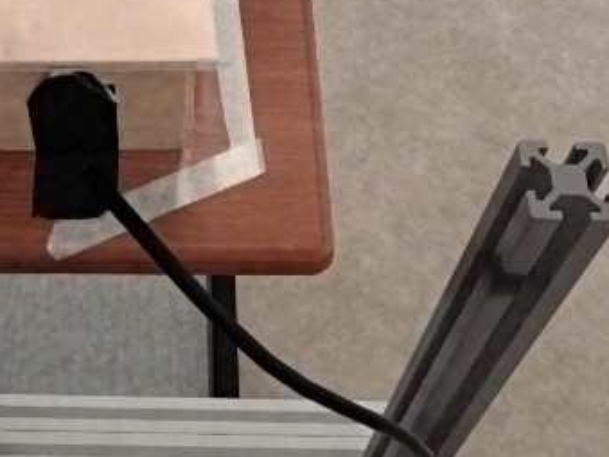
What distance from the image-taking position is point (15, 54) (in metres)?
0.567

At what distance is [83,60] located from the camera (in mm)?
571

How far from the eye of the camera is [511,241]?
0.814ft

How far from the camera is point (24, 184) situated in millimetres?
646

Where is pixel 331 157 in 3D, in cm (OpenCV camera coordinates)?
(3.5, -9.3, 147.8)

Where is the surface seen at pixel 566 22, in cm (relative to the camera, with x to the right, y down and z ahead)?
(38.0, -29.9, 164.4)

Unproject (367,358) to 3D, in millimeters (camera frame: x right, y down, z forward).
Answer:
(72, 150, 1345)

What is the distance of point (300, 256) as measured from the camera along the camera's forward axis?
2.125 ft

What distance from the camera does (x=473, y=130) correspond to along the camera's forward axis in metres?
1.528

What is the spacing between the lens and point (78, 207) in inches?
25.29

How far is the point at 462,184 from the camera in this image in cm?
148.2

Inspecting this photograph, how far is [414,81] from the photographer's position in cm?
155.6
